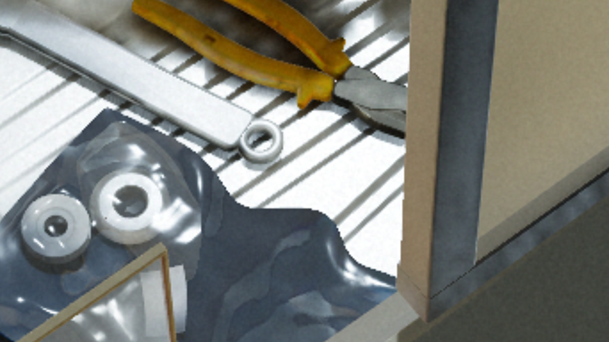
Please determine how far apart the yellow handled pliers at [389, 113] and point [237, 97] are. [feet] approx. 0.3 ft
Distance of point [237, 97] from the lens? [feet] approx. 6.9 ft
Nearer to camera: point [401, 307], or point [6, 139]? point [401, 307]
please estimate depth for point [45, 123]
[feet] approx. 6.9 ft
